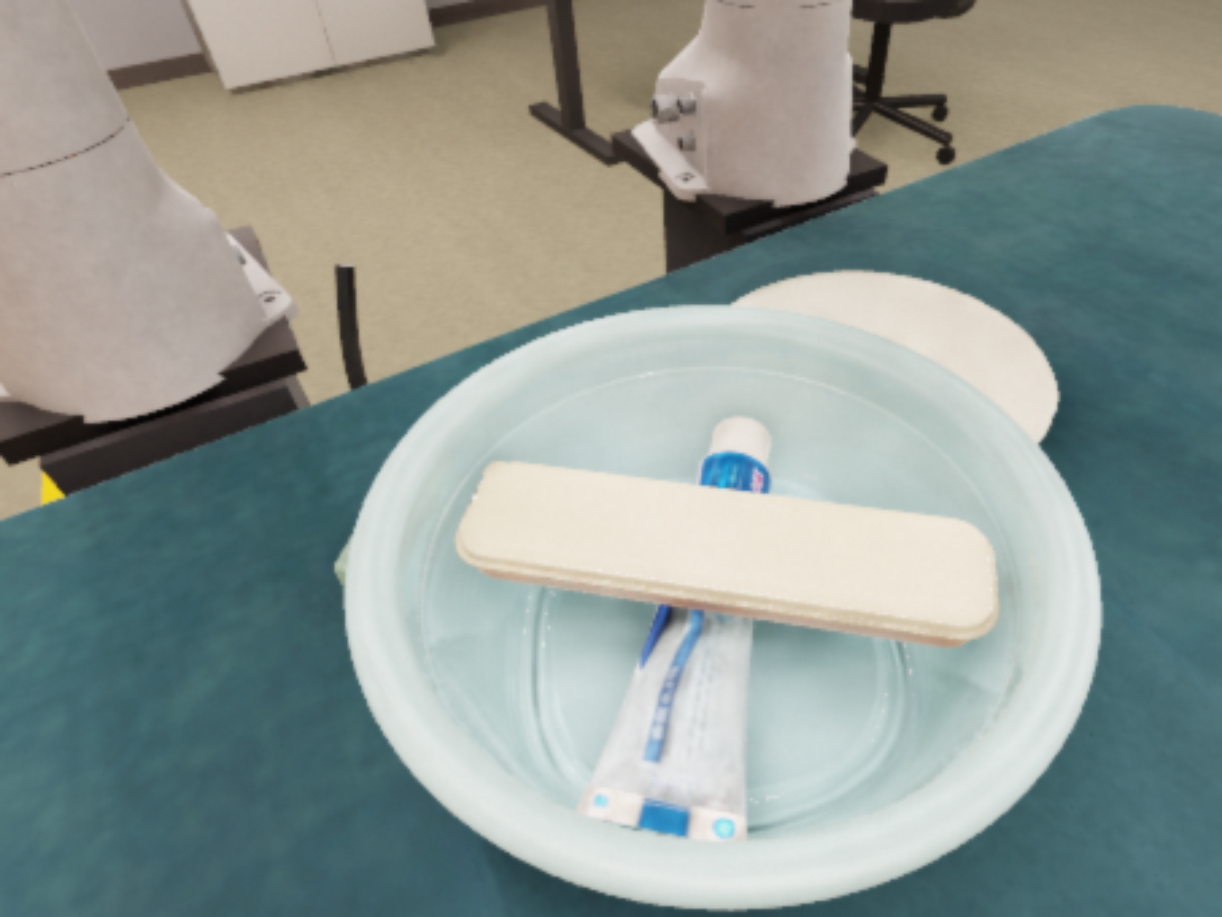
Q: Could you tell me the width of the beige long case located at (592, 524)? Reply in plain English.
A: I'd put it at 49 mm.
Q: I need the length of the beige long case located at (592, 524). Reply in plain English.
A: About 201 mm.
